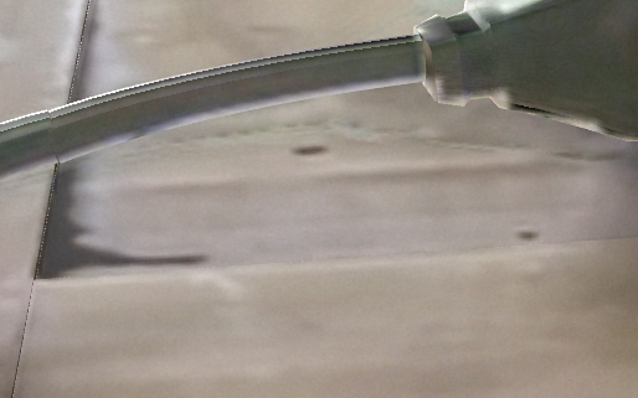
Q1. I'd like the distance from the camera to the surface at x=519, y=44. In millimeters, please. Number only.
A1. 356

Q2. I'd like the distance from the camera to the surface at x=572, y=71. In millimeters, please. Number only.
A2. 358

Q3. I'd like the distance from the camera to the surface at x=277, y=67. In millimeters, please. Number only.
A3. 354

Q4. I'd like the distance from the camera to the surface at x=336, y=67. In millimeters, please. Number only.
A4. 354

